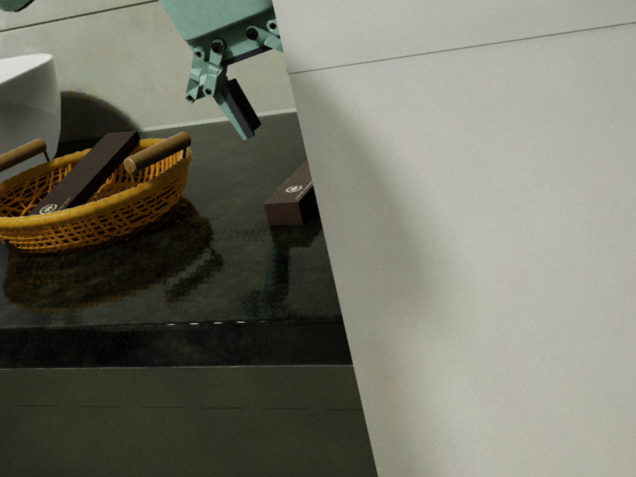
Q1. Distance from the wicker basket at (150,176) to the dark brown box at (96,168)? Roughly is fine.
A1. 0.06 m

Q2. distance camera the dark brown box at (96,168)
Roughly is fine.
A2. 0.81 m

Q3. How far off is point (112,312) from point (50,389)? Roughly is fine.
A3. 0.85 m

